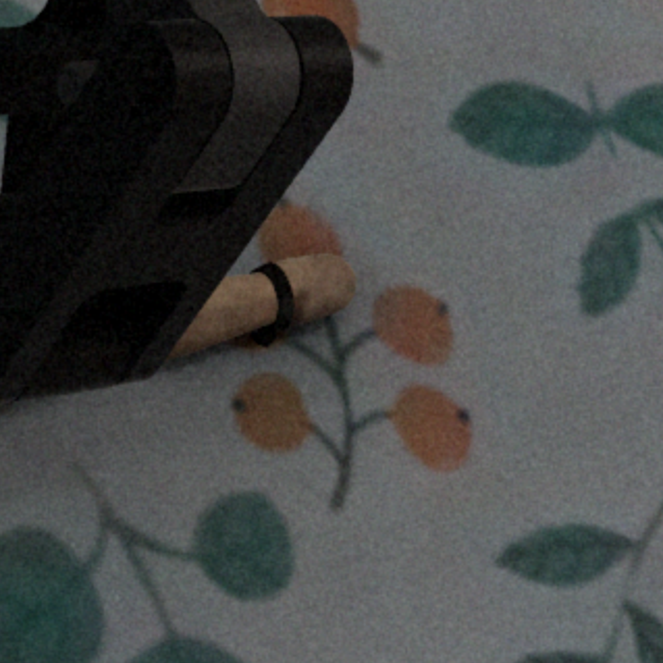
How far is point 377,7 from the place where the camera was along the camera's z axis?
1.913 feet

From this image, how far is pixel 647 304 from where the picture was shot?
0.571 m

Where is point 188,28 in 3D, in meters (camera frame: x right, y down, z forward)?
(-0.015, -0.031, 0.262)

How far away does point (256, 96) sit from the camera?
10.46 inches

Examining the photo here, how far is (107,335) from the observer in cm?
29.9

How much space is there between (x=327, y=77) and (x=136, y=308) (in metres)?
0.044

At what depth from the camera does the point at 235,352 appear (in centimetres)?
52.2

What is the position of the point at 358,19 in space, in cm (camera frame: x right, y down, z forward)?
(0.6, -7.1, 57.9)

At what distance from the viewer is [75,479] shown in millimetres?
493

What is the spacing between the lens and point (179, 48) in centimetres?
25.9

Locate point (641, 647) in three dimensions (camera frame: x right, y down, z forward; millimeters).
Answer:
(64, 66, 524)

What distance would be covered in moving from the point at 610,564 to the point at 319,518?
66mm

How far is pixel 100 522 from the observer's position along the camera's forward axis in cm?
49.1

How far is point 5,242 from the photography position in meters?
0.285
